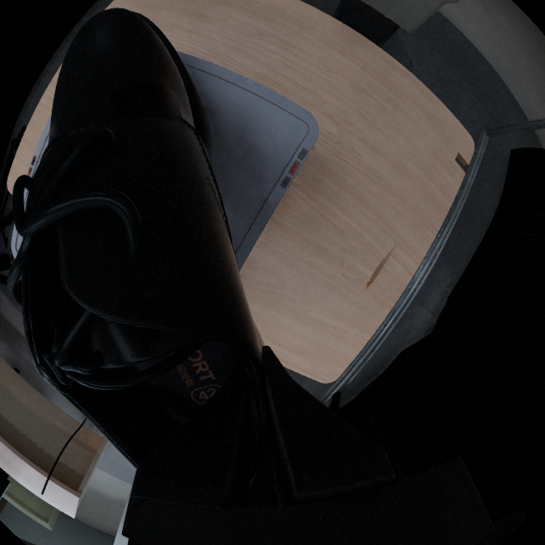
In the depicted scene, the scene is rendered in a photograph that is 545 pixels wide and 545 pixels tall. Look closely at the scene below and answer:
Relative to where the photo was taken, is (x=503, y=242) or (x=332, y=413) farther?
(x=503, y=242)

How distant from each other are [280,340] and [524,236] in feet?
4.627

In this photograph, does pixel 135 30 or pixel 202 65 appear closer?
pixel 135 30

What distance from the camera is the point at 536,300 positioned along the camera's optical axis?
0.667m

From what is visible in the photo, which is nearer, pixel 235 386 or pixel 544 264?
pixel 235 386

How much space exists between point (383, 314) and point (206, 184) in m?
0.426

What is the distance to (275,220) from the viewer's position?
0.364 meters

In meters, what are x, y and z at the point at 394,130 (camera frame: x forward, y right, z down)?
(0.342, 0.208, -0.236)

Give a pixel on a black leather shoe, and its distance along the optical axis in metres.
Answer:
[133,110], 0.063 metres

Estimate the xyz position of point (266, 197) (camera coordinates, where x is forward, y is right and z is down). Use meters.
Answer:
(0.188, -0.004, -0.057)

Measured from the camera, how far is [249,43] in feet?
0.930

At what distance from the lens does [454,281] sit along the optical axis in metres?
1.244

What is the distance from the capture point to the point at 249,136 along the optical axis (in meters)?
0.173

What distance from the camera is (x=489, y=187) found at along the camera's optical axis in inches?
43.97

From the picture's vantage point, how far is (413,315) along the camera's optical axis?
49.76 inches

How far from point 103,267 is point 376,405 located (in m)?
1.458

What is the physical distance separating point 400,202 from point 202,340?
0.412 m

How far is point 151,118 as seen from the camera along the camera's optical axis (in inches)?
2.54
